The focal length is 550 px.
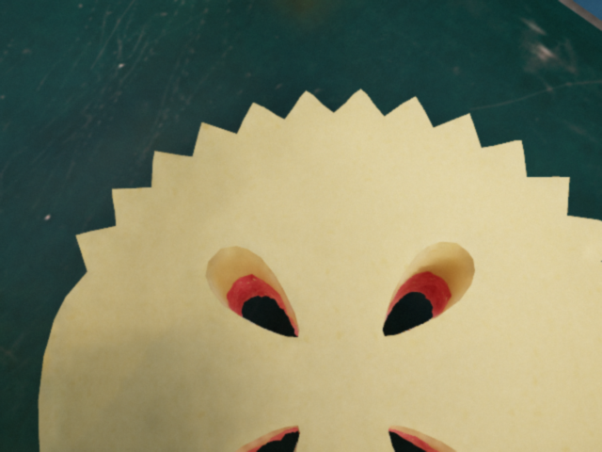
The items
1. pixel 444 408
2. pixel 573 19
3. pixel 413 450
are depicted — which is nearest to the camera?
pixel 444 408

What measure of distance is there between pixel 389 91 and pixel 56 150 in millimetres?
119

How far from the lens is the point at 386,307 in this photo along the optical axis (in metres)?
0.090

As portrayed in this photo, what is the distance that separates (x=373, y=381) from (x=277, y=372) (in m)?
0.015

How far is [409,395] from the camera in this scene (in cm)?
8.5

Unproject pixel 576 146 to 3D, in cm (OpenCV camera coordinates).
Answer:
(9.2, -2.6, 18.2)

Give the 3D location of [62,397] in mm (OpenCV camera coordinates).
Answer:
(-38, 27, 88)

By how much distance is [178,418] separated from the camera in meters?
0.086

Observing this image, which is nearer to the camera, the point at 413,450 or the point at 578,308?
the point at 578,308

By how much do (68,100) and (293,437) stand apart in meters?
0.141

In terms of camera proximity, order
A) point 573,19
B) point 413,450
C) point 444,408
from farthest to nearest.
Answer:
point 573,19 → point 413,450 → point 444,408

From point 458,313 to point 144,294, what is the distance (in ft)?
0.172

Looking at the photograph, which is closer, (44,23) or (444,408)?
(444,408)

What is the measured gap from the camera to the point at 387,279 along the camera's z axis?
3.60 inches

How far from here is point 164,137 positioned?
7.54 inches

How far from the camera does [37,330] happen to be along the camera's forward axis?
169 mm

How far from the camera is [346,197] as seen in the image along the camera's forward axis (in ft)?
0.317

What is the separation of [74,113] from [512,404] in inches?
6.86

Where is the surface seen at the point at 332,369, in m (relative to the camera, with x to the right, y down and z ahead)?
(0.005, 0.023, 0.087)

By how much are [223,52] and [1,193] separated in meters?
0.092

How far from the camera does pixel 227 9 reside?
0.211 m

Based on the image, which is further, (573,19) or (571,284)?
(573,19)

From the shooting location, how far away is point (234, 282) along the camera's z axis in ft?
0.372
